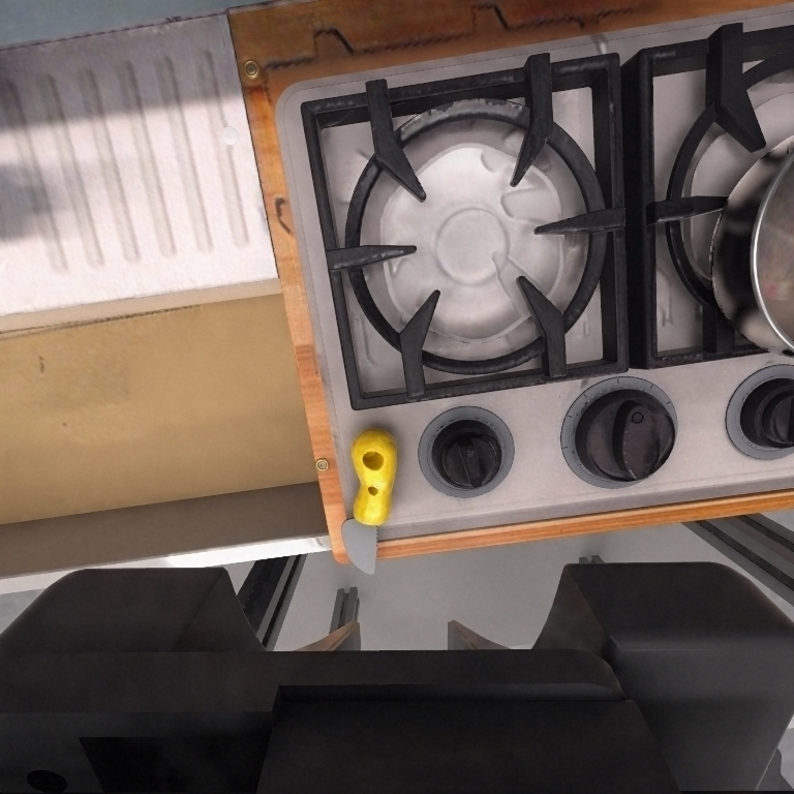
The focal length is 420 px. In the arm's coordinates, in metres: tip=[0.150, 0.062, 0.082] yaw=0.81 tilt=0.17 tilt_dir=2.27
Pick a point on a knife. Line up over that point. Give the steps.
Knife: pixel (361, 537)
Where the gripper would land: (400, 512)
Error right in the image ≈ -0.021 m
Error up in the image ≈ -0.009 m
Image right, in the arm's axes = (cos(yaw), sin(yaw)) = (cos(0.81), sin(0.81)) = (0.689, 0.724)
Image up, in the arm's axes = (-sin(yaw), cos(yaw)) = (-0.724, 0.689)
Move = error right × image right + error up × image up = -0.021 × (0.689, 0.724) + (-0.009) × (-0.724, 0.689) = (-0.008, -0.021) m
New position = tip + move = (0.150, 0.062) + (-0.008, -0.021) = (0.142, 0.041) m
Length of the move = √((-0.008)² + (-0.021)²) = 0.022 m
Lined up to begin with (within 0.02 m)? 0.022 ≥ 0.02, so no
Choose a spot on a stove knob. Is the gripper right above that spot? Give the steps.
Stove knob: pixel (475, 458)
Where the gripper would land: (400, 512)
Error right in the image ≈ 0.036 m
Error up in the image ≈ 0.039 m
Image right, in the arm's axes = (cos(yaw), sin(yaw)) = (cos(0.81), sin(0.81)) = (0.689, 0.724)
Image up, in the arm's axes = (-sin(yaw), cos(yaw)) = (-0.724, 0.689)
Move = error right × image right + error up × image up = 0.036 × (0.689, 0.724) + 0.039 × (-0.724, 0.689) = (-0.003, 0.053) m
New position = tip + move = (0.150, 0.062) + (-0.003, 0.053) = (0.147, 0.115) m
Length of the move = √((-0.003)² + 0.053²) = 0.053 m
Lined up (within 0.02 m)? 0.053 ≥ 0.02, so no
